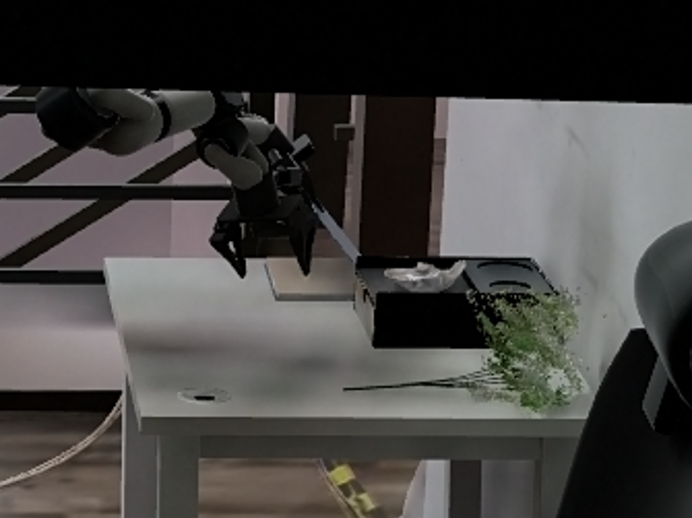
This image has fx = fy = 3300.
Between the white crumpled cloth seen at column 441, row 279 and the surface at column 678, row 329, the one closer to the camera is the surface at column 678, row 329.
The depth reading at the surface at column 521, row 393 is 431 cm.
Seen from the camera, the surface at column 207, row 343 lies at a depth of 447 cm.
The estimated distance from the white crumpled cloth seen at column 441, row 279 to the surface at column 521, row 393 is 29 cm.
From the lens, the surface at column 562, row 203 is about 455 cm away.
